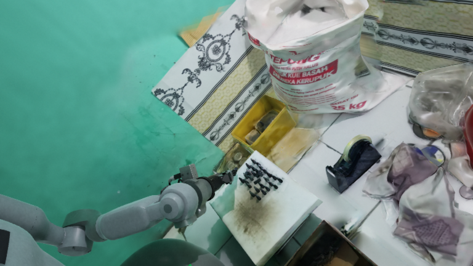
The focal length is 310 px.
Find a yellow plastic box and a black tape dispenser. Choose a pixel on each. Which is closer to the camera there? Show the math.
Yellow plastic box: pixel (281, 120), depth ≈ 117.2 cm
Black tape dispenser: pixel (347, 173), depth ≈ 92.7 cm
Comparison: 92.7 < 117.2
Closer: black tape dispenser
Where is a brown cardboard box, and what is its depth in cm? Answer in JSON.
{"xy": [350, 255], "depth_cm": 78.1}
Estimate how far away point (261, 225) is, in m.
0.91
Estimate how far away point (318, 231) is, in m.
0.80
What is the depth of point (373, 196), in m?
0.89
